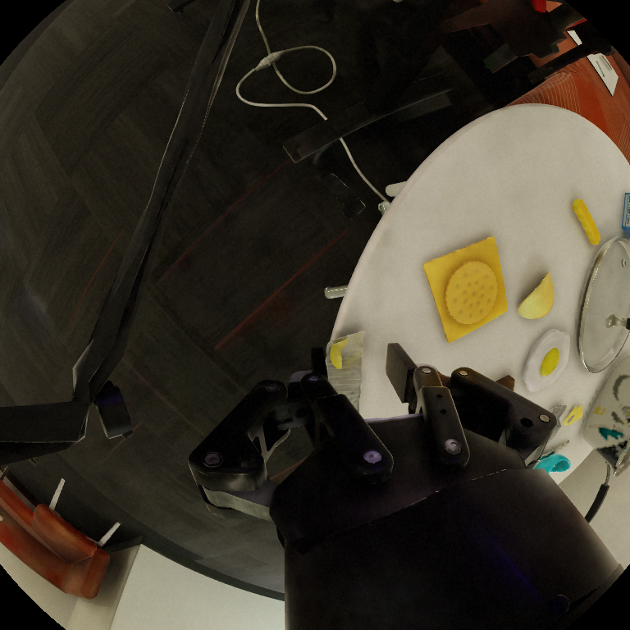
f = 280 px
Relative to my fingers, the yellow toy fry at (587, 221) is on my right.
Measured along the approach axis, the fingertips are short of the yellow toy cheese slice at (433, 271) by 0.02 m.
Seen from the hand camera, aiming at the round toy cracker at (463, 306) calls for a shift up.
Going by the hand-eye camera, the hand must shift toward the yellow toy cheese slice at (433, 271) up.
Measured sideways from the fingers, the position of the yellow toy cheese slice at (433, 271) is 0.06 m right.
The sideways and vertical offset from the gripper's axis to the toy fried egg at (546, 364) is 0.20 m right and 0.03 m down.
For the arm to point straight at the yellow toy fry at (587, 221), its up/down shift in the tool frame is 0.11 m up.
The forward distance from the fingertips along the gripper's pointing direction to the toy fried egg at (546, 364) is 0.01 m.
